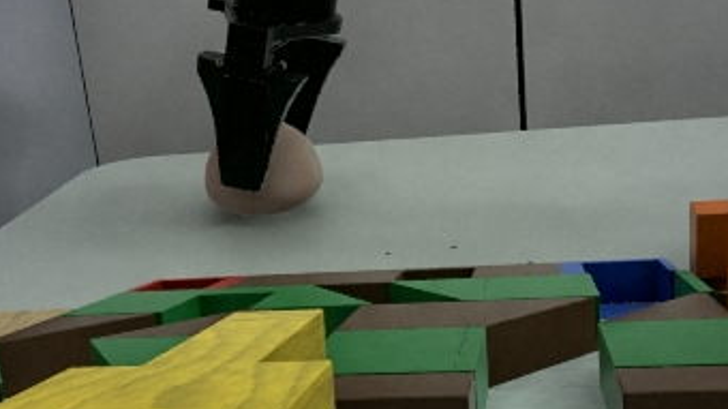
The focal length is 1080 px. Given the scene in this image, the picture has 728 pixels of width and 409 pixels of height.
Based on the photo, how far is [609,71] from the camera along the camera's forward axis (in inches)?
31.48

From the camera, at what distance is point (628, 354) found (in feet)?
0.64

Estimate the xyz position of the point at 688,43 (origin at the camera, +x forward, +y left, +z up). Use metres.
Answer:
(0.788, -0.234, 0.115)

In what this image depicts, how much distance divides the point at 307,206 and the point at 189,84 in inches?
9.92

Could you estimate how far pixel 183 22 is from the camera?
2.716 ft

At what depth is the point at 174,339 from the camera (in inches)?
9.54

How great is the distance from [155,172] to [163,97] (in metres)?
0.10

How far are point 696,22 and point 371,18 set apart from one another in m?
0.23

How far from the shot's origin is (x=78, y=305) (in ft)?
1.62

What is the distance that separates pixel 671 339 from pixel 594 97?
2.027 ft

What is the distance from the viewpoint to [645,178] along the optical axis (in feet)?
2.04

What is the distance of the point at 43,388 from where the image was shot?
0.13 metres

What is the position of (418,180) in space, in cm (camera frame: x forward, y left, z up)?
(66.5, -3.4, 1.4)

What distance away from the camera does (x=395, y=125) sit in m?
0.83

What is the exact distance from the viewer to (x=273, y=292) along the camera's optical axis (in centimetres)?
31.9

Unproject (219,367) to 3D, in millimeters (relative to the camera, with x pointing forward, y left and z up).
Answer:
(138, 19, -21)

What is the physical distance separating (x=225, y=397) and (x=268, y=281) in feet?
0.75

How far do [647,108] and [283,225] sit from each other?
0.34 metres
